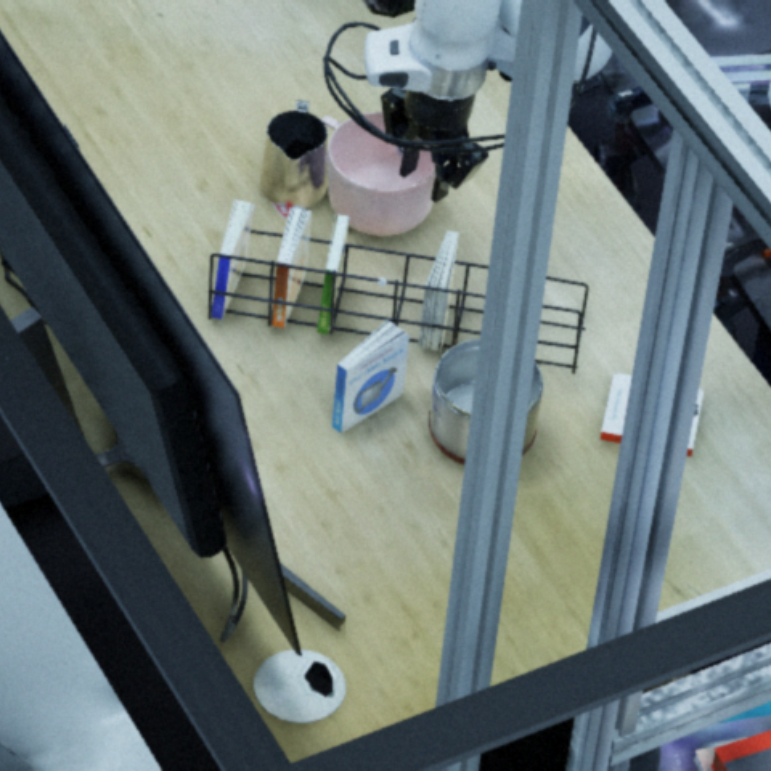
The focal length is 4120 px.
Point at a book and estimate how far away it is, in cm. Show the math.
Pixel: (370, 363)
Edges: (332, 411), (407, 345)
Span in pixels = √((407 − 332)² + (411 − 345)²) = 100 px
Actual span ≈ 10.6 cm
Distance from the camera = focal length × actual span / span in pixels = 4120 × 10.6 / 100 = 436.7 cm
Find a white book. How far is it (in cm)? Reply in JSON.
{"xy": [297, 248], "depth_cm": 441.4}
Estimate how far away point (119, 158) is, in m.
4.613
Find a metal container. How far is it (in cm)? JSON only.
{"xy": [305, 171], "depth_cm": 454.9}
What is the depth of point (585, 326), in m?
4.513
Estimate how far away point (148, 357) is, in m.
3.878
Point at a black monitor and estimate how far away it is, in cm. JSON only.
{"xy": [196, 455], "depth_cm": 395.1}
